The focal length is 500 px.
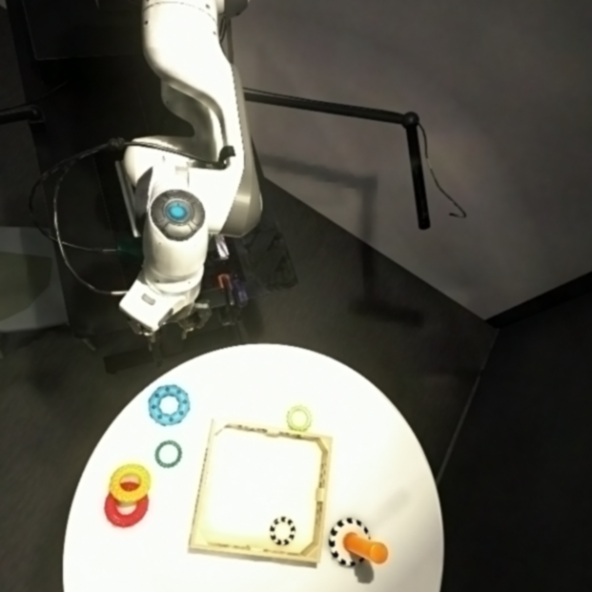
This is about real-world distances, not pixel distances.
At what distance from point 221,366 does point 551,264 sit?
1639 millimetres

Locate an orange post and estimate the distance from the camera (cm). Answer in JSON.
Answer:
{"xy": [349, 551], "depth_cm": 119.1}

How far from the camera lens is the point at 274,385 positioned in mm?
1297

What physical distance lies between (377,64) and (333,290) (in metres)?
1.14

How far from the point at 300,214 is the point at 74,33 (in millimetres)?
1508

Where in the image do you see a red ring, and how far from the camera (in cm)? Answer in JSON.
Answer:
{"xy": [111, 508], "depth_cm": 109.4}

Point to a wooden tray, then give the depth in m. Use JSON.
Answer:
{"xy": [254, 476], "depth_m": 1.212}

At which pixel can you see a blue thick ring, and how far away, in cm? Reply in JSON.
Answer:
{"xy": [162, 418], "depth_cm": 117.6}

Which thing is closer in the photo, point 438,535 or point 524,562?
point 438,535

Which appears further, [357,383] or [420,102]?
[420,102]

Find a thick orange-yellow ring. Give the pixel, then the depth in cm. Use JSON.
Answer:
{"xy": [123, 472], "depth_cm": 112.1}

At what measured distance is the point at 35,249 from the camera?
184.7 centimetres

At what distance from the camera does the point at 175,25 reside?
0.69 meters

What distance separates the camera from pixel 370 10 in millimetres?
1672

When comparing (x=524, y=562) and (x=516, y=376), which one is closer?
(x=524, y=562)

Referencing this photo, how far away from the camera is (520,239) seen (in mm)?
2178

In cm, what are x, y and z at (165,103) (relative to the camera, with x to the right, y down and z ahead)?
(-24.7, -36.4, 94.5)

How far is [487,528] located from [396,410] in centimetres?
92.0

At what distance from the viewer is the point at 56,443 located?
2061mm

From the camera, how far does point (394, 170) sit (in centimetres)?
221.0

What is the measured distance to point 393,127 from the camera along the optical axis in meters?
2.02

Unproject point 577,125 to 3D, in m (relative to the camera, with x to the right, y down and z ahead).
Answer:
(0.920, -0.558, 1.642)
